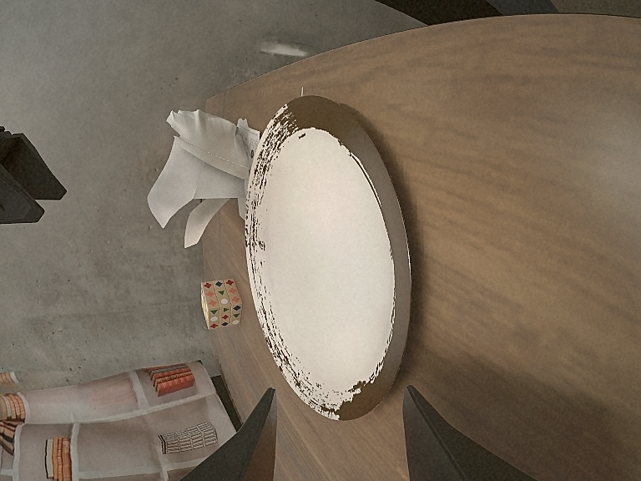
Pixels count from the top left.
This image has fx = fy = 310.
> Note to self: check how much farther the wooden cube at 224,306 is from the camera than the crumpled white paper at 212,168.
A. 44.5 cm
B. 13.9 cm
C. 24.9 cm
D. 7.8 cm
B.
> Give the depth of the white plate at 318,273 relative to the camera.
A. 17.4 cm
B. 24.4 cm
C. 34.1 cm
B.
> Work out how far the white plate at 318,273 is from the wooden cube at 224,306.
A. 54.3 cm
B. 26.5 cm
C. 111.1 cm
B.
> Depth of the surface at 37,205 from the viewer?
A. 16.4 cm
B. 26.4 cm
A.
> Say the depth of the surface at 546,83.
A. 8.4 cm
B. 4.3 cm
A.
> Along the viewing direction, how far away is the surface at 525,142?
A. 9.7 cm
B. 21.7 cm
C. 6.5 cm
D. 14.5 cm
A.
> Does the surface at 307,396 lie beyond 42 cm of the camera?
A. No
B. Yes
A.
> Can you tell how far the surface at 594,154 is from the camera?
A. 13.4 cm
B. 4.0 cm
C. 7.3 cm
C.
